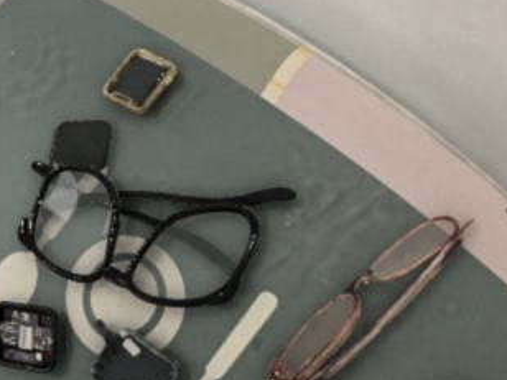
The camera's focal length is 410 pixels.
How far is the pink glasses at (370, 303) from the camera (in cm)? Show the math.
Real size ≈ 3.0 cm
Edges: (350, 283), (388, 322)
Size in the image = √((388 − 350)² + (322 − 283)²) = 54 px
Depth = focal length × real size ÷ size in the image = 410 × 3.0 ÷ 54 = 22.8 cm
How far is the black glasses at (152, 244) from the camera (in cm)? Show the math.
Real size ≈ 6.3 cm
Edges: (145, 302), (159, 192)
Size in the image = √((159 − 145)² + (302 − 192)²) = 111 px
Depth = focal length × real size ÷ size in the image = 410 × 6.3 ÷ 111 = 23.3 cm
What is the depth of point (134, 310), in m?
0.225
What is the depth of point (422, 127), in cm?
26.2
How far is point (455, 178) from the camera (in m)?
0.255
